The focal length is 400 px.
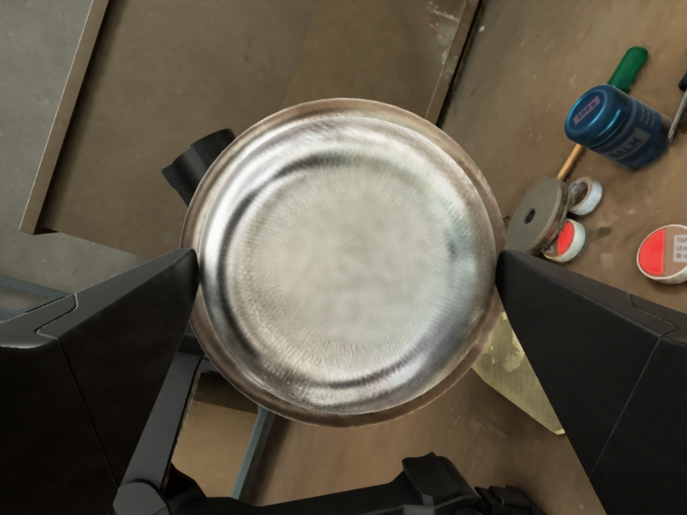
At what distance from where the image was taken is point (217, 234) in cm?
10.5

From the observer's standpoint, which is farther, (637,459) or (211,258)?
(211,258)

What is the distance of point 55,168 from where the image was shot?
889mm

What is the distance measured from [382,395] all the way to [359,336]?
18 mm

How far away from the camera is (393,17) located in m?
1.04

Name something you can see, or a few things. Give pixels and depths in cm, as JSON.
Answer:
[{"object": "green handled screwdriver", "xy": [620, 75], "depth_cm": 52.3}, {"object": "large grey disc", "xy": [529, 216], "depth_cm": 60.4}, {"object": "round metal dish", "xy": [296, 298], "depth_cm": 10.5}, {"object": "dark blue container", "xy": [651, 135], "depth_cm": 44.1}, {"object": "small white tape roll", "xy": [574, 187], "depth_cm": 54.7}]

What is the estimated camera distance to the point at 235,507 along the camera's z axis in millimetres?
398

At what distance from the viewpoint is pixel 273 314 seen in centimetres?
10.5

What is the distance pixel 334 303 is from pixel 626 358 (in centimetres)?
6.4

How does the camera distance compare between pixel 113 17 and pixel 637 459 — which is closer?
pixel 637 459

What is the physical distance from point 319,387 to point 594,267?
0.50m

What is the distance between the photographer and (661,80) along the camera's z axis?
0.49 m

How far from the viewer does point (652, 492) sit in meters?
0.07

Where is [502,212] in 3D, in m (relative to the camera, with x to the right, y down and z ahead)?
(0.285, -0.080, 0.713)

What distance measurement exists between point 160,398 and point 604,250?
51.7cm

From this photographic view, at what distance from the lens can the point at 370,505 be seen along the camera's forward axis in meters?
0.40

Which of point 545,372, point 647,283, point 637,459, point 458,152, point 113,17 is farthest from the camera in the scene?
point 113,17

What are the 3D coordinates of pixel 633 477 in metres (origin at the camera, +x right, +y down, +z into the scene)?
(0.052, 0.039, 0.071)
